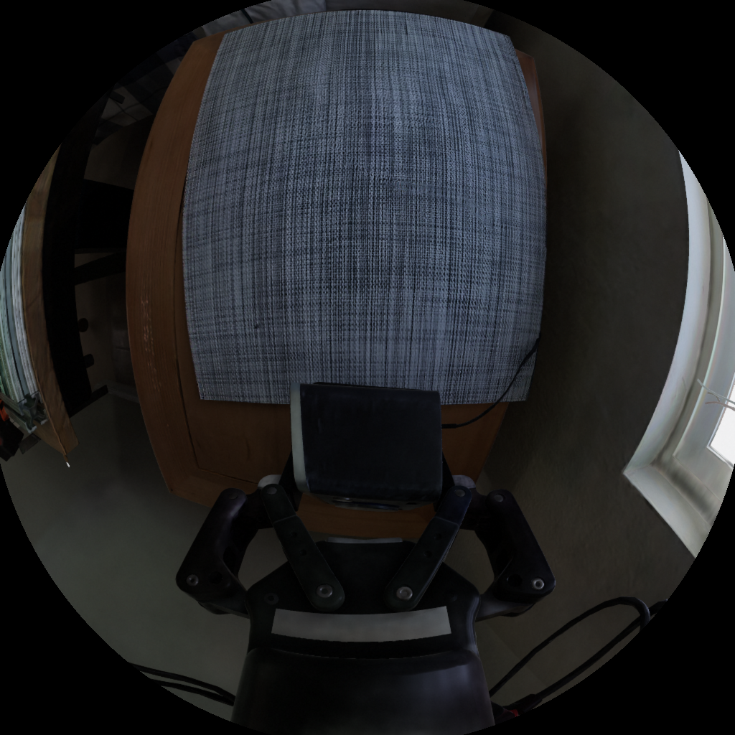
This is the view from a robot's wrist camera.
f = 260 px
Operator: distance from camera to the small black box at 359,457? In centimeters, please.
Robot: 11.7
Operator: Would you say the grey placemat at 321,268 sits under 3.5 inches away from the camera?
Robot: nope
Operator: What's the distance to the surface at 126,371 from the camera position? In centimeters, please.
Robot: 89.5
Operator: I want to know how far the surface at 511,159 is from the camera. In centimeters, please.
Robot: 15.4
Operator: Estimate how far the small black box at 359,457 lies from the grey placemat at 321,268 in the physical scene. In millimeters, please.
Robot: 144
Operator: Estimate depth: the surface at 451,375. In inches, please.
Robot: 8.7
